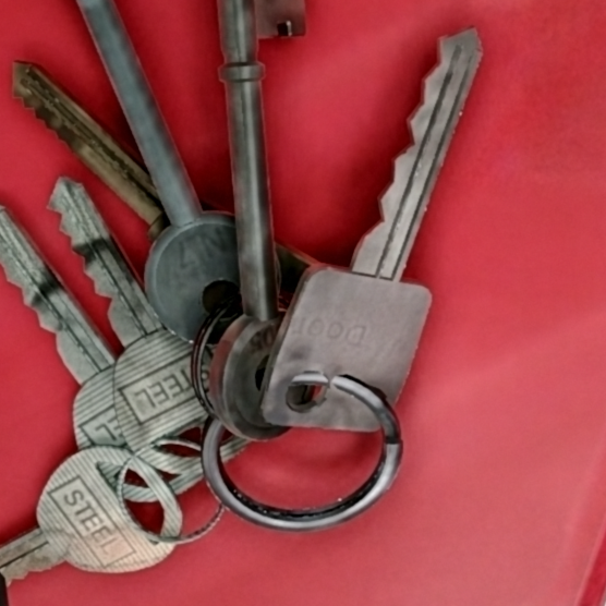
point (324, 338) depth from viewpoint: 13.1 cm
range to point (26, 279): 14.6 cm
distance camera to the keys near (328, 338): 13.1 cm
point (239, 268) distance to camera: 13.4 cm
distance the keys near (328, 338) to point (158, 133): 3.7 cm
